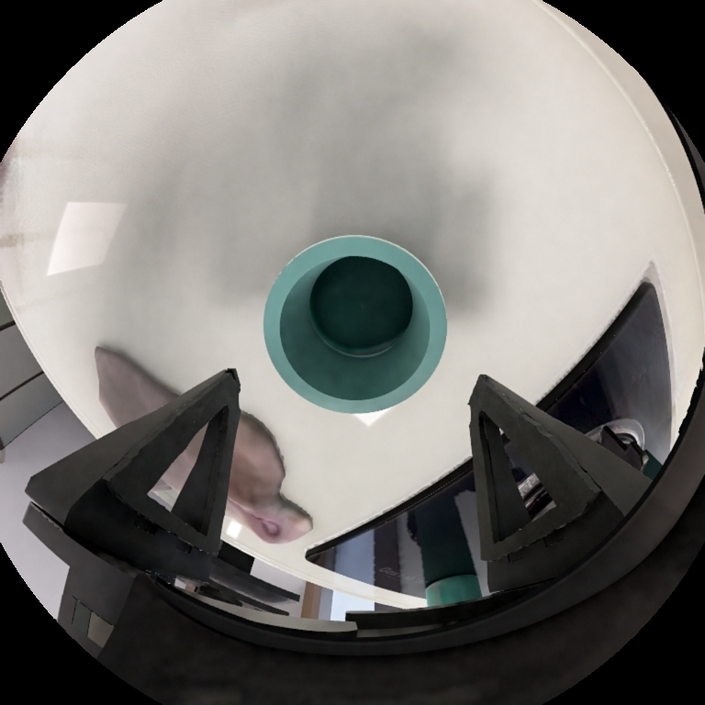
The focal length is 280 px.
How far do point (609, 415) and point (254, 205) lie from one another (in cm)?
29.6

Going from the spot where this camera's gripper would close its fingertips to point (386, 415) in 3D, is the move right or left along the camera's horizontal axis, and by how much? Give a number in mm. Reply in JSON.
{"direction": "right", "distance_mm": 20}

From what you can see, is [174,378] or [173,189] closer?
[173,189]

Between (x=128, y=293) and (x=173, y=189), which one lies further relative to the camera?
(x=128, y=293)

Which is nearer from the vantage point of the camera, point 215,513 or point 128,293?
point 215,513

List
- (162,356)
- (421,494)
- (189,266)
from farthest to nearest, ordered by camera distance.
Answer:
(421,494), (162,356), (189,266)

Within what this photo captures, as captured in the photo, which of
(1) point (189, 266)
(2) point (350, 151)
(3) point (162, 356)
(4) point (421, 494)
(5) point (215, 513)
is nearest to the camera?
(5) point (215, 513)

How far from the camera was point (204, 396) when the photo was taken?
74mm

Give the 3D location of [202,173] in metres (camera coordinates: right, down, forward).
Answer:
(-0.085, -0.102, 0.118)

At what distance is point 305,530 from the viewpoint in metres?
0.206

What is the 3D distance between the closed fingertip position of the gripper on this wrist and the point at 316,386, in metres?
0.015

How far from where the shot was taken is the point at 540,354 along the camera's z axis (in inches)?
5.83

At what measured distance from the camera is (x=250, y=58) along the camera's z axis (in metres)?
0.088

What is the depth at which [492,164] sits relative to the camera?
0.111m

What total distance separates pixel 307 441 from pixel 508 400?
5.43 inches

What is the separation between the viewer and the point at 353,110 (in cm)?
10.4

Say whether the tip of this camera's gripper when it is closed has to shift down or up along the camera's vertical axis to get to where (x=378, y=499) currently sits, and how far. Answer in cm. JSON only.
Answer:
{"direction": "down", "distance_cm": 10.5}

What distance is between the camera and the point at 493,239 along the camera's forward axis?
0.413 ft

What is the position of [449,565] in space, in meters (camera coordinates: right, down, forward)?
(0.109, 0.239, 0.231)

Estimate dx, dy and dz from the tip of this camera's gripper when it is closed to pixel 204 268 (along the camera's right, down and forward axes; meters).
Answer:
(-0.086, -0.061, 0.039)

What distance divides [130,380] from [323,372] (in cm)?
15.9

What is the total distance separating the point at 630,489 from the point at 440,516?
0.195m

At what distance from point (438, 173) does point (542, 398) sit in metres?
0.159

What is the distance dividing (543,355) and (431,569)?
25.9cm

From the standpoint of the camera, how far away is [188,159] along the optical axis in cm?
11.4

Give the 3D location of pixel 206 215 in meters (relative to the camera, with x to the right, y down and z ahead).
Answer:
(-0.082, -0.077, 0.127)

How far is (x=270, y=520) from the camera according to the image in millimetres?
188
